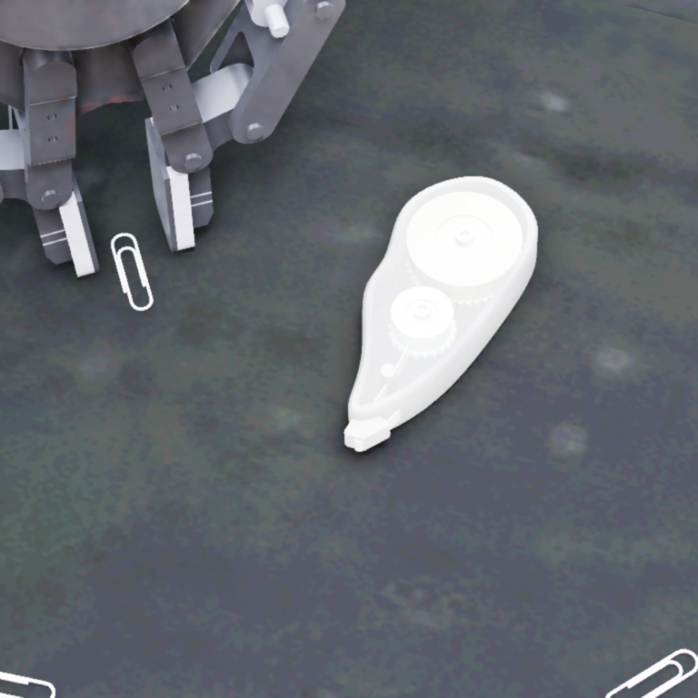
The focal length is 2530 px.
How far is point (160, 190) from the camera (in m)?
0.712
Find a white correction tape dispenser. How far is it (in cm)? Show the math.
Location: (458, 274)
Opposite edges: (366, 285), (485, 345)
Span in the image = sqrt((485 - 366)^2 + (345 - 285)^2) = 133 px
Actual span: about 3.7 cm
Distance from the camera = focal length * actual span / span in the image = 2530 * 3.7 / 133 = 70.4 cm
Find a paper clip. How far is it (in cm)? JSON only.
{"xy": [659, 665], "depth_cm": 64.9}
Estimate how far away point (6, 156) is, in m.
0.679
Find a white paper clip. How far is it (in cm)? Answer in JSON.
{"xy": [136, 254], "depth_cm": 72.5}
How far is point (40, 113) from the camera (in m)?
0.646
